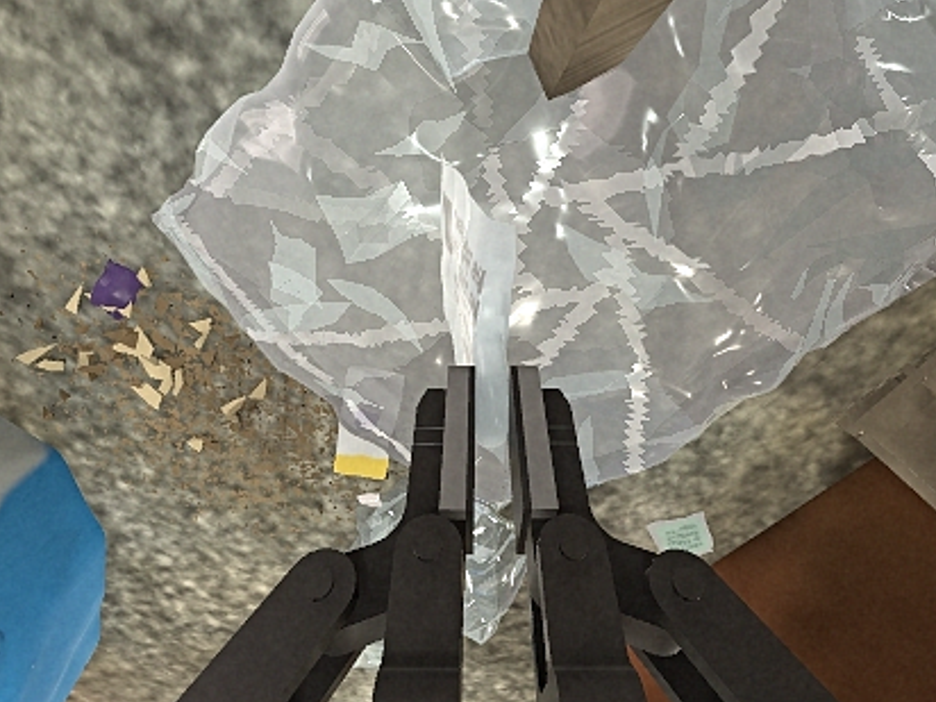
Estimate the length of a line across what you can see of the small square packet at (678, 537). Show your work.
Physical size ≈ 3.9 cm
Edge pixels: (656, 542), (708, 532)
Size in pixels = √((708 - 656)² + (542 - 532)²) = 53 px
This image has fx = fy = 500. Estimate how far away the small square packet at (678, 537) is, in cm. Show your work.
Depth = focal length · physical size / size in pixels = 500 · 3.9 / 53 = 36.8 cm
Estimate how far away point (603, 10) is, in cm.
14.5
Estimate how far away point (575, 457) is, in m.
0.107
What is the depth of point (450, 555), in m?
0.088
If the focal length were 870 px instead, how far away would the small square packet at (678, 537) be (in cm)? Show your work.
Depth = focal length · physical size / size in pixels = 870 · 3.9 / 53 = 64.0 cm
